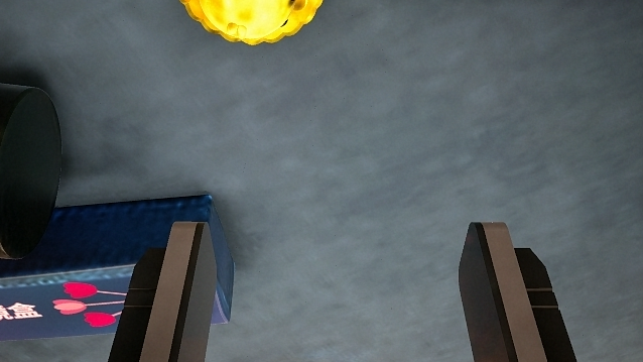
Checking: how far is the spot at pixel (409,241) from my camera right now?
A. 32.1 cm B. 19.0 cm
A
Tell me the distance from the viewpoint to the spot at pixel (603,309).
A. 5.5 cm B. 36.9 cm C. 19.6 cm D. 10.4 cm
B
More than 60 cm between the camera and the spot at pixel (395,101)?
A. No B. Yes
A
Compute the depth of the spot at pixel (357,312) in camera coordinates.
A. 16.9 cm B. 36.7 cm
B
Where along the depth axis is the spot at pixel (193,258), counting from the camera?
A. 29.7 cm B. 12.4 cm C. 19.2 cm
B
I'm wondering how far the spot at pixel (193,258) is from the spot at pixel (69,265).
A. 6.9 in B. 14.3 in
A
